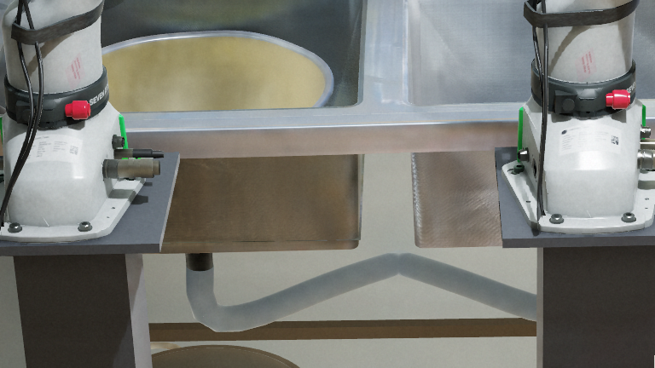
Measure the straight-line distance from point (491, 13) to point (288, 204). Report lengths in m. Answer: Looks like 0.50 m.
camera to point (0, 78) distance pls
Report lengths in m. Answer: The depth is 2.91 m.
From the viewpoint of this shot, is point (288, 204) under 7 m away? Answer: yes
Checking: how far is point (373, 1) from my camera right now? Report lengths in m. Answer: Somewhere near 3.06 m.
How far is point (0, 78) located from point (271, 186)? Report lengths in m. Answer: The distance is about 0.42 m.
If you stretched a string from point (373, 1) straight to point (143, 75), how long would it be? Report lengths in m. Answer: I get 0.35 m.
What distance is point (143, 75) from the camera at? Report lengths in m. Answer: Estimated at 3.12 m.
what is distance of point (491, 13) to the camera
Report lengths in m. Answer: The camera is 3.10 m from point (491, 13).
